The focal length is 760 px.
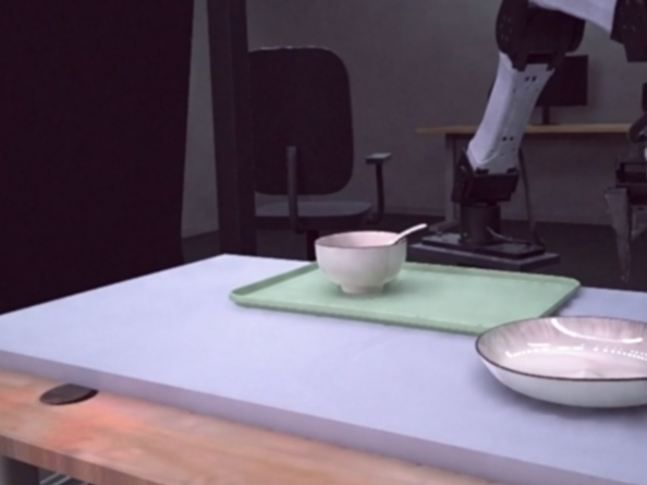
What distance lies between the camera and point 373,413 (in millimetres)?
588

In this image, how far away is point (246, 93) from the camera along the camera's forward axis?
7.128 feet

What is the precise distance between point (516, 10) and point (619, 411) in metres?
0.520

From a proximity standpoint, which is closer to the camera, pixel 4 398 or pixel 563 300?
pixel 4 398

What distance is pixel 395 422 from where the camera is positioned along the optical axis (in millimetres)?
570

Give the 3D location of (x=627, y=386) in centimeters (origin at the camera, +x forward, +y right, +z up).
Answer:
(54.7, 22.1, -10.4)

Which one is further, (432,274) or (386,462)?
(432,274)

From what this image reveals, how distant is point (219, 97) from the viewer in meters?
2.151

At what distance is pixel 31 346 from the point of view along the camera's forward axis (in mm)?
799

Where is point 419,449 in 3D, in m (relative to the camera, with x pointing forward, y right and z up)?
(0.543, 0.069, -0.147)

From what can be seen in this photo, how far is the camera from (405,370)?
681mm

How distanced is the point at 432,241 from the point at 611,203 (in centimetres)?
56.4

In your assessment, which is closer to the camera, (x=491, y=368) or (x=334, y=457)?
(x=334, y=457)

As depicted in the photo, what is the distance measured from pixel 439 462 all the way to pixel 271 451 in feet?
0.416

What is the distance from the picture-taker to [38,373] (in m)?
0.764

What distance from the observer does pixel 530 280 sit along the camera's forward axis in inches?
38.89

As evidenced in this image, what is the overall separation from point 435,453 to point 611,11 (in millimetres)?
465
